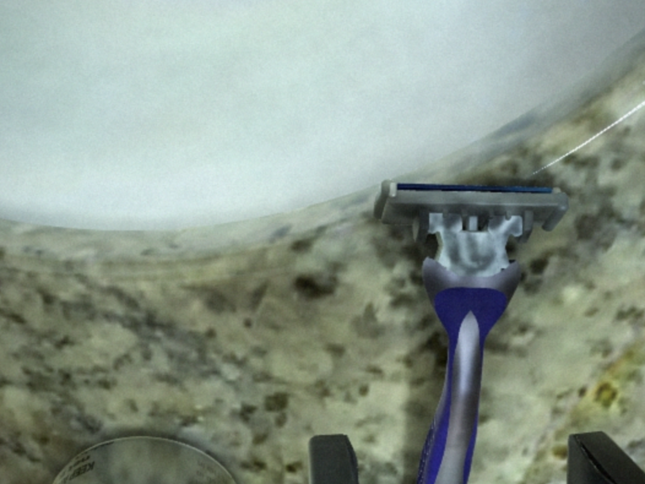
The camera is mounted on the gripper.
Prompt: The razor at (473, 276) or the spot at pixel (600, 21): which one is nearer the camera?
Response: The razor at (473, 276)

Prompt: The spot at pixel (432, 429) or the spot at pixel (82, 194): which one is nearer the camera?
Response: The spot at pixel (432, 429)

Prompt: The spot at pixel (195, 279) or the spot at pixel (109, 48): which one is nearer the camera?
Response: The spot at pixel (195, 279)

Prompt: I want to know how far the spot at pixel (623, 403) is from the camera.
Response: 8.9 inches

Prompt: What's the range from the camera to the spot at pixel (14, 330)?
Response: 8.2 inches

